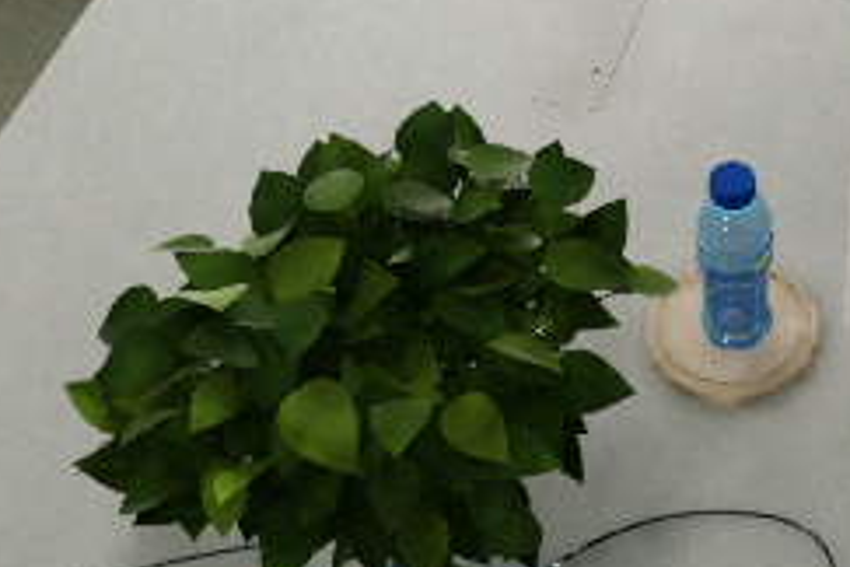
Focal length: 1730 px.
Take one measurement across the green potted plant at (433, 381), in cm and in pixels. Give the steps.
Actual span ≈ 40.4 cm
Edge pixels: (177, 238), (583, 465)
Span in pixels = √((583 − 177)² + (465 − 238)²) = 465 px
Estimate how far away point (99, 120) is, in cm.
190.2
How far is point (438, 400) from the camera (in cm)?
135.0
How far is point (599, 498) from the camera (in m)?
1.578
